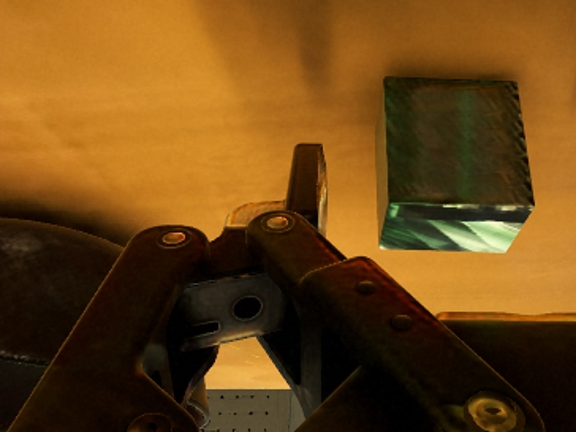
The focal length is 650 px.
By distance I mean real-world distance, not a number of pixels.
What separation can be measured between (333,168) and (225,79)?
5.6 centimetres

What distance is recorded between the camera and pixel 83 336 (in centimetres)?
9.5

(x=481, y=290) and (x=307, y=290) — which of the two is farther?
(x=481, y=290)

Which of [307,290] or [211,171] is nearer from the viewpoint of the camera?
[307,290]

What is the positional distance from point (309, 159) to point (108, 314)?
0.215 feet

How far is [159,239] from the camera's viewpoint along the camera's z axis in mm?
117

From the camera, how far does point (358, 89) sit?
18.5cm

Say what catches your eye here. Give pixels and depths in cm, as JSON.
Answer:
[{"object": "green block", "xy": [466, 146], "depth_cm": 16.7}]

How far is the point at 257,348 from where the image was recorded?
0.427 m

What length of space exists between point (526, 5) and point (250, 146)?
99 millimetres

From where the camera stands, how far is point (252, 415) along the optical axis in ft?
3.433

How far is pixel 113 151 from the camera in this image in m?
0.224

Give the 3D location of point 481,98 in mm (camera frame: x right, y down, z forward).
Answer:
(53, -32, 173)

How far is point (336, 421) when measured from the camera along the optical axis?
3.22 inches

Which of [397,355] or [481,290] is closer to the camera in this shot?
[397,355]

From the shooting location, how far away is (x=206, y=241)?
4.61 inches

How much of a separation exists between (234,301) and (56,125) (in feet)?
0.401

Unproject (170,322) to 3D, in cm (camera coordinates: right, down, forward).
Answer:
(-2.1, 1.9, 11.9)
